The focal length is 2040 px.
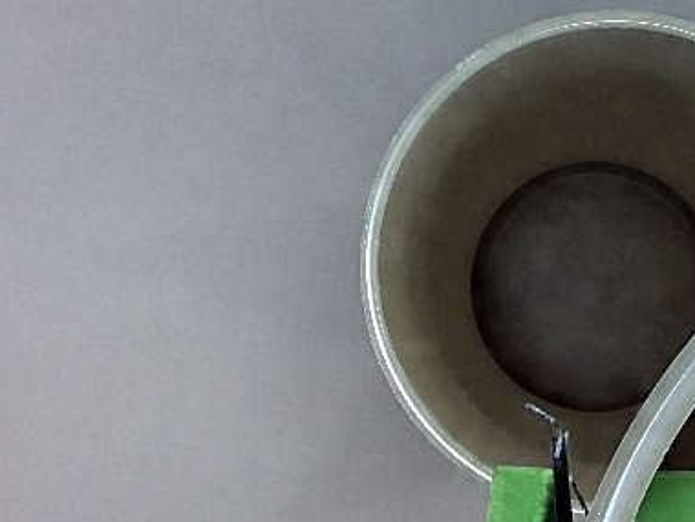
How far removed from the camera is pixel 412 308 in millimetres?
396

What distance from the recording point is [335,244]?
520 mm

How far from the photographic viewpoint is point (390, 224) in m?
0.367

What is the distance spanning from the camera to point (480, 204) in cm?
47.5

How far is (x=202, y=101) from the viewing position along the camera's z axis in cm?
52.5

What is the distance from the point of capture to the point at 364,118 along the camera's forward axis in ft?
1.709

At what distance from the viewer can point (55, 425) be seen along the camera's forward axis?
0.526m

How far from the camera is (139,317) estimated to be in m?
0.525

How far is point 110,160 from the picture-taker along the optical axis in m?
0.527
